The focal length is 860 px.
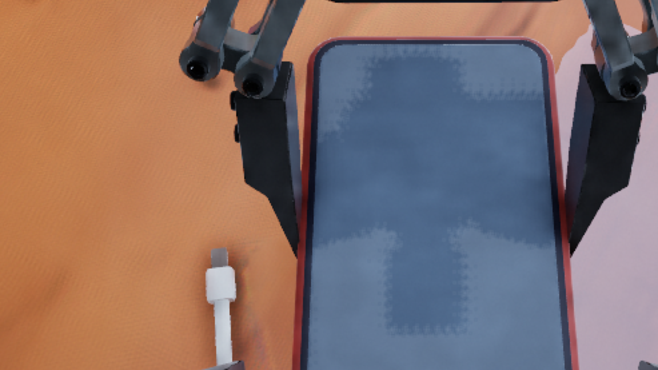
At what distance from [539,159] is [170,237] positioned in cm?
16.1

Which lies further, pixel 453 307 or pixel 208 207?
pixel 208 207

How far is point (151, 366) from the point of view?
12.89 inches

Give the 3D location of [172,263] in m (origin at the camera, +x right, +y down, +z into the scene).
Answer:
(-0.061, 0.031, 0.343)

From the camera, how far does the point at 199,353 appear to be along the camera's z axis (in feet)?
1.076

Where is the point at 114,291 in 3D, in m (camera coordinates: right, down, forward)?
(-0.083, 0.041, 0.340)

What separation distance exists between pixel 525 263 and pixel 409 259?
33 mm

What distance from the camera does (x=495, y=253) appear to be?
240mm

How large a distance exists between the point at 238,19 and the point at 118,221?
4.11 inches

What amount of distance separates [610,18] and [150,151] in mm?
224

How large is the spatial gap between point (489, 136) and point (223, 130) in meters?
0.144

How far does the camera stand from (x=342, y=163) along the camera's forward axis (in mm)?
255

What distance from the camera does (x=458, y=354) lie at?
0.229 m

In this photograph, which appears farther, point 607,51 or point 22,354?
point 22,354

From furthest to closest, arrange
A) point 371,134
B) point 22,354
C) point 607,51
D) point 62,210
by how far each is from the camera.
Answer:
point 62,210 > point 22,354 > point 371,134 > point 607,51

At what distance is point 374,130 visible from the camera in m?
0.259

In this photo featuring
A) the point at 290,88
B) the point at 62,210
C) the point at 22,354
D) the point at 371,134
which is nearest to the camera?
the point at 290,88

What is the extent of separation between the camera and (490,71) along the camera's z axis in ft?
0.868

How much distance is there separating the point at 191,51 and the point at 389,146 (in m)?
0.073

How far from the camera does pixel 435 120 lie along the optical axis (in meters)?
0.259

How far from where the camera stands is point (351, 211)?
9.80 inches

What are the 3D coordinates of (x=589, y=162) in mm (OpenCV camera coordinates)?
(67, -6, 219)
